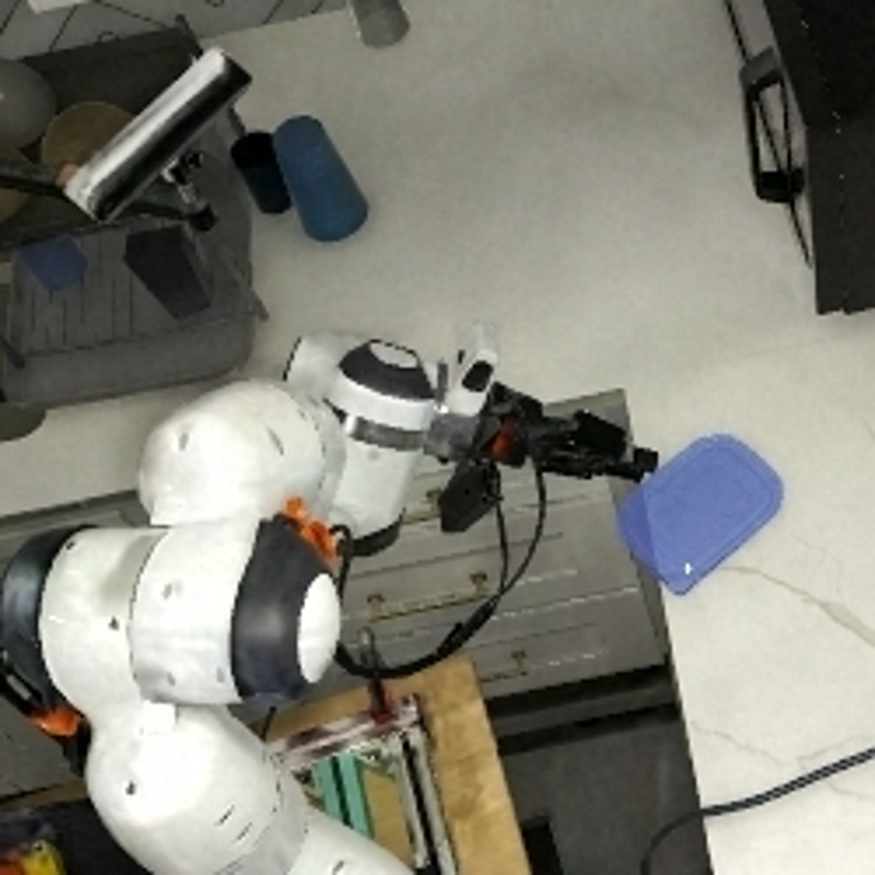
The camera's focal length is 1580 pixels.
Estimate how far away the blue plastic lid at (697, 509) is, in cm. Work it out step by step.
Physical size ~ 16.1 cm
Opposite edges: (644, 563), (755, 451)
Size in pixels = sqrt((755 - 644)**2 + (563 - 451)**2) = 158 px
Distance = focal length * physical size / size in pixels = 1580 * 16.1 / 158 = 161.0 cm
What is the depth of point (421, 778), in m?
1.617
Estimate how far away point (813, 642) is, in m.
1.474
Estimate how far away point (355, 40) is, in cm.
196.2
